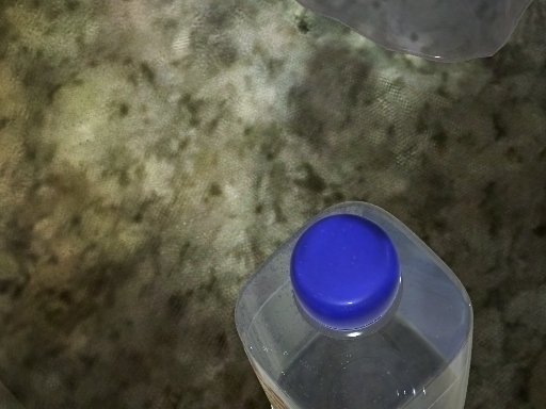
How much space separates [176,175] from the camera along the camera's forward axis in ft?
2.070

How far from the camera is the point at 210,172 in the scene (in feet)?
2.067

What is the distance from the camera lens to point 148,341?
0.609 meters

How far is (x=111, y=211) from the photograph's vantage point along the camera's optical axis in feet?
2.062

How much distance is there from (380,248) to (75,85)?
0.260 m

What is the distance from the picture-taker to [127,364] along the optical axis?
60.7cm

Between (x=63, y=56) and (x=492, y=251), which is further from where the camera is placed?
(x=63, y=56)

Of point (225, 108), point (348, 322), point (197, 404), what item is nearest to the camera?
point (348, 322)

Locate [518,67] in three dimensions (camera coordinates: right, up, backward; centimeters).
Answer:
(10.1, 5.6, -63.2)

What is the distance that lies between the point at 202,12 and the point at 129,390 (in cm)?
16.5

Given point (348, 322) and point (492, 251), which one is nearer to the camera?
point (348, 322)

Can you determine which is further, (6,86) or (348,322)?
(6,86)

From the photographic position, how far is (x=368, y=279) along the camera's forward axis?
42.0cm

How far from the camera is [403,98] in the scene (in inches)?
24.91

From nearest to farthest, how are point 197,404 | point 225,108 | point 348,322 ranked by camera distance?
point 348,322, point 197,404, point 225,108

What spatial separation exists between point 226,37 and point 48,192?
99 millimetres

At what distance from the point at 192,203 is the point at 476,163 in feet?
0.381

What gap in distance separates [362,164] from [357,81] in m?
0.037

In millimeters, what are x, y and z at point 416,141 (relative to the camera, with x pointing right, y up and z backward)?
(58, 26, -626)

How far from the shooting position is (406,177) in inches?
24.46

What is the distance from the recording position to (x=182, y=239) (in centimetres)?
62.2

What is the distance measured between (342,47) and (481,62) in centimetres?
5.8

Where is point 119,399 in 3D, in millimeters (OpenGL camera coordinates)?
(-60, -77, -602)
